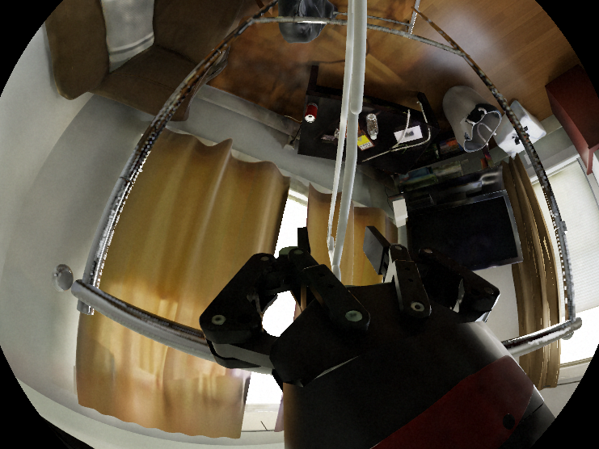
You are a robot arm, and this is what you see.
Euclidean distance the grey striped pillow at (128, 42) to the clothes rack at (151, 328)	135.4 centimeters
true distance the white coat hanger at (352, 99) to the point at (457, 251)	178.9 centimeters
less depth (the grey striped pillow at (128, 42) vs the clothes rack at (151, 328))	the clothes rack
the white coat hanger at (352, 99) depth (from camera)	10.2 centimeters
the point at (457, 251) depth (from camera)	141.3 centimeters
